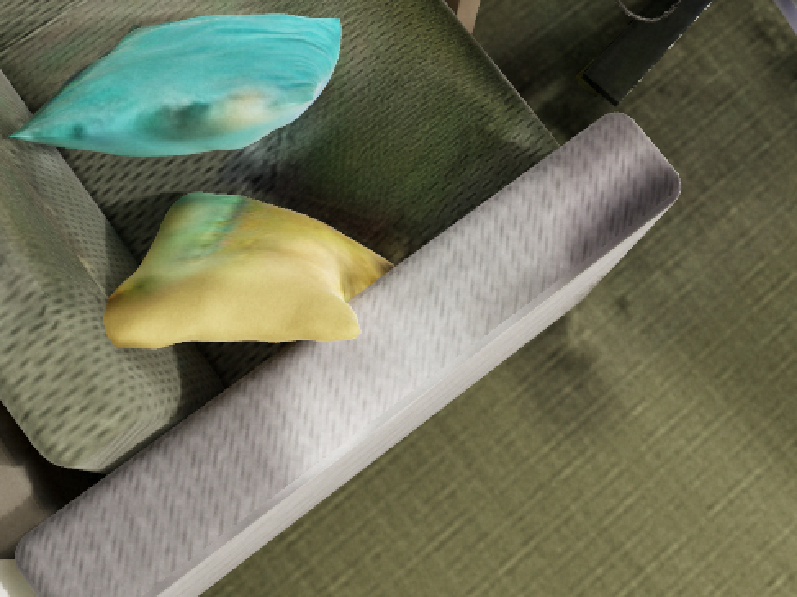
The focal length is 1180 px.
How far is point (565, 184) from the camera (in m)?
1.24
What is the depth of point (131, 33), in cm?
140.1
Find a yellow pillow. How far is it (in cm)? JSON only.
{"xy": [244, 244], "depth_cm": 122.1}
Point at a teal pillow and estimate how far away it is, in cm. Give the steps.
Position in the image: (164, 67)
Endpoints: (47, 100), (333, 71)
Size in pixels = √((333 − 47)² + (100 − 71)²) = 287 px
Real size ≈ 29.7 cm
Depth = focal length × real size / size in pixels = 1180 × 29.7 / 287 = 122.1 cm
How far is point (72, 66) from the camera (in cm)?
142.9
